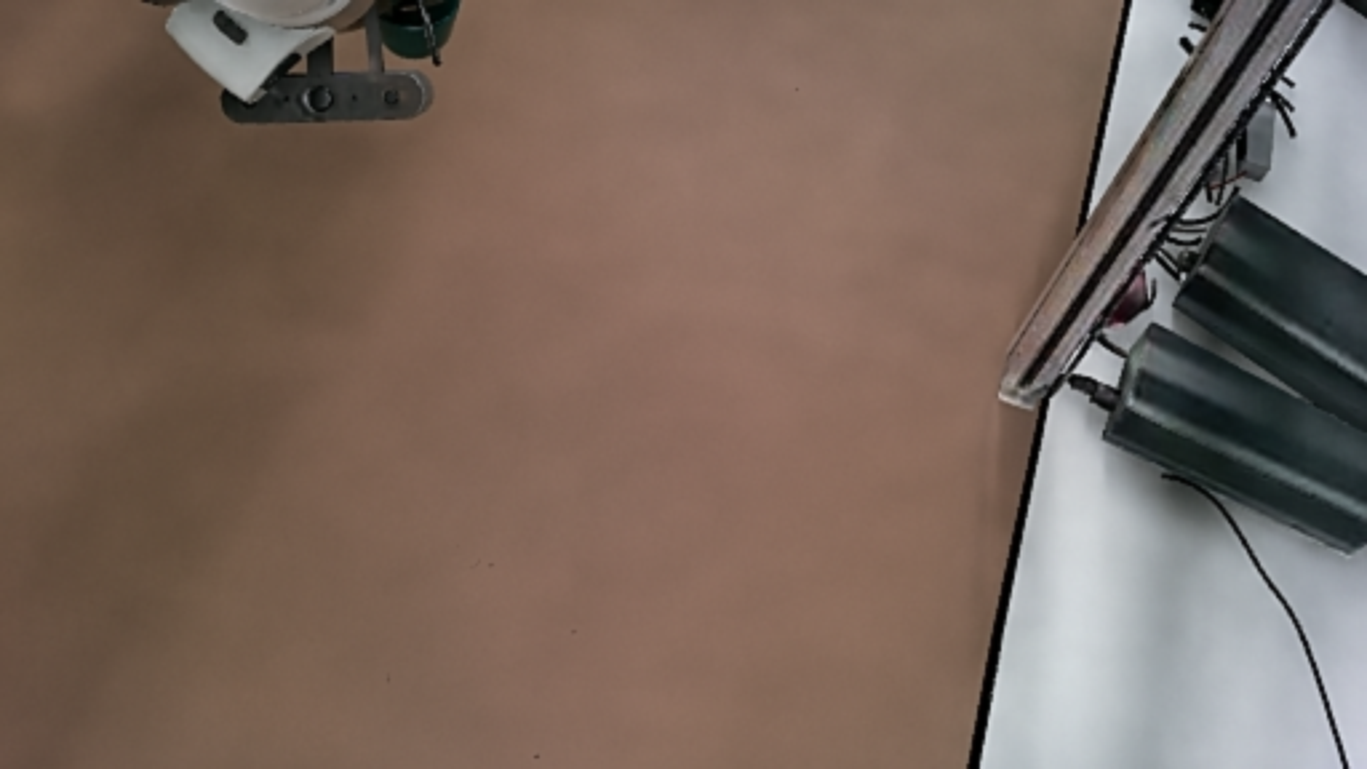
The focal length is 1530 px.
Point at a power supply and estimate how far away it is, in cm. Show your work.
Location: (1280, 476)
Edges: (1221, 498), (1277, 387)
Apparent size = sqrt((1277 - 1221)^2 + (498 - 387)^2) = 124 px
Physical size ≈ 10.6 cm
Distance from the camera = focal length * physical size / apparent size = 1530 * 10.6 / 124 = 130.8 cm
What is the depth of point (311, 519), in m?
1.147
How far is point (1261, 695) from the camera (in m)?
1.205
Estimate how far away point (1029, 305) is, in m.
1.365
